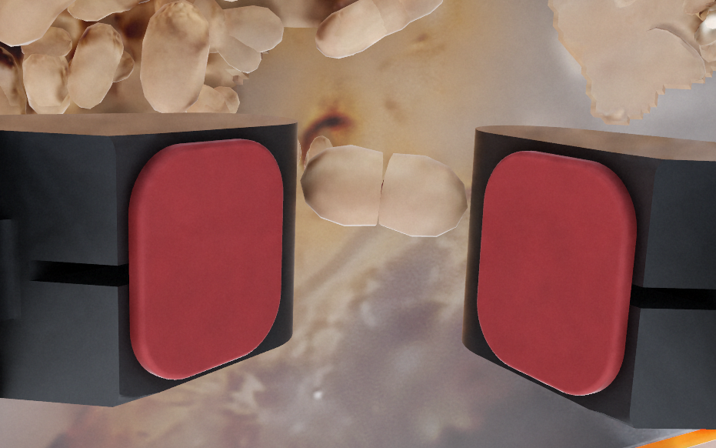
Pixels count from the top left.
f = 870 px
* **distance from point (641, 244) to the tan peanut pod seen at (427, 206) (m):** 0.041
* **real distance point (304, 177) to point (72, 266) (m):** 0.045
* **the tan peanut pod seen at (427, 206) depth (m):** 0.148
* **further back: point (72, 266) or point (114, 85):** point (114, 85)
